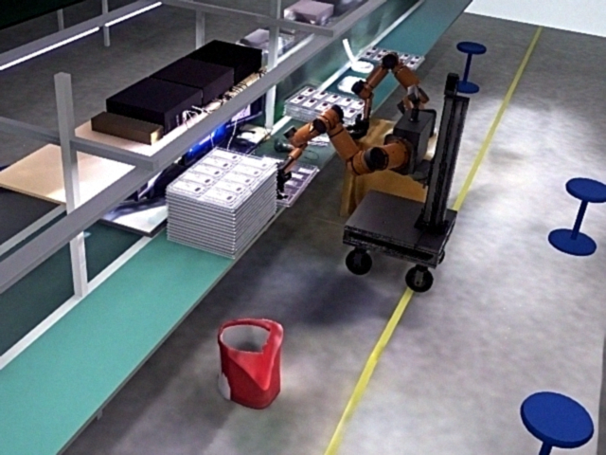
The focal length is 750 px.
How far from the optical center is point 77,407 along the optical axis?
268.8 centimetres

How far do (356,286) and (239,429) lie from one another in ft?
4.662

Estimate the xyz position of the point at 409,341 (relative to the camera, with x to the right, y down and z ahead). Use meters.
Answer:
(0.616, 0.660, 4.319)

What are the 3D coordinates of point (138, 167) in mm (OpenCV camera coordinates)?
(-611, -224, 2775)

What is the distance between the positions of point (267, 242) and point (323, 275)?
20.27 inches

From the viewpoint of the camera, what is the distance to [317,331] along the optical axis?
4.332 m

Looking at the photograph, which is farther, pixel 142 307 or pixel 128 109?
pixel 128 109

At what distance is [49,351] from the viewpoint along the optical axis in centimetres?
292.6

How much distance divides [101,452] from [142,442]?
18.9 centimetres

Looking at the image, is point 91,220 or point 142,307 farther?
point 142,307

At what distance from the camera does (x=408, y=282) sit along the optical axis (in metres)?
4.701

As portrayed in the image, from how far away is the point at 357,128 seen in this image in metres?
4.793

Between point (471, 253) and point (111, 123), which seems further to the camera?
point (471, 253)

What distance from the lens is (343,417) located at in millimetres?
3762

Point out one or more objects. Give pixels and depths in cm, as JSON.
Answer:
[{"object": "red container", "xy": [240, 368], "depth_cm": 358.3}, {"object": "brown carton", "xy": [129, 128], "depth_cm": 356.1}, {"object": "black box", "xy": [161, 94], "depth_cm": 380.8}, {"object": "clear tray", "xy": [301, 183], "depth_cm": 428.8}]

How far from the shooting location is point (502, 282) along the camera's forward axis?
491.5 cm

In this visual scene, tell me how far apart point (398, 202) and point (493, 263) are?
825mm

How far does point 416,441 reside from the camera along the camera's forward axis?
3668 mm
